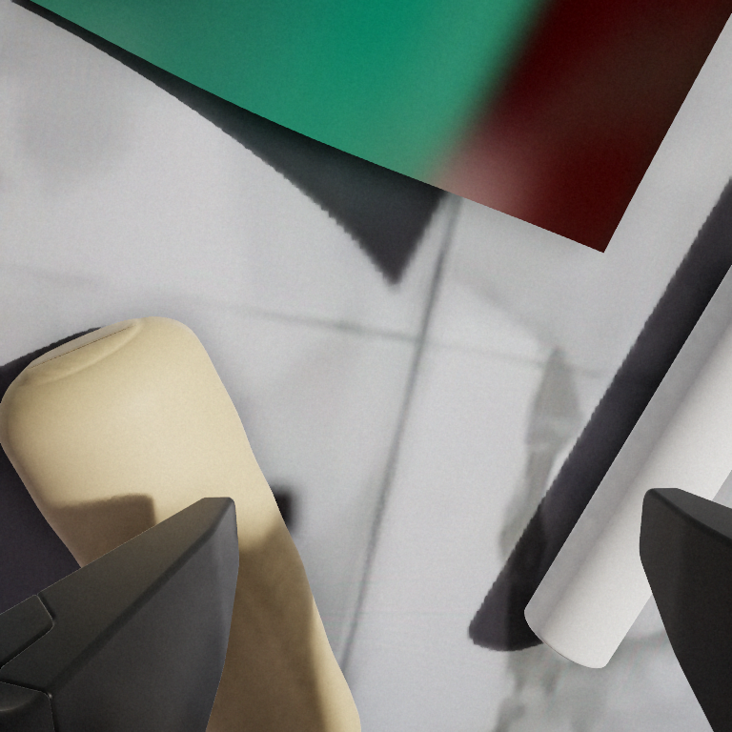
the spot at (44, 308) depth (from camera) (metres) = 0.142
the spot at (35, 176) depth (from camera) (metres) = 0.135
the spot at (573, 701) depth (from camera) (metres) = 0.196
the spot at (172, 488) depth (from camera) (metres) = 0.123
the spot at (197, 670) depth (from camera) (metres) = 0.087
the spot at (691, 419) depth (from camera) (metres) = 0.154
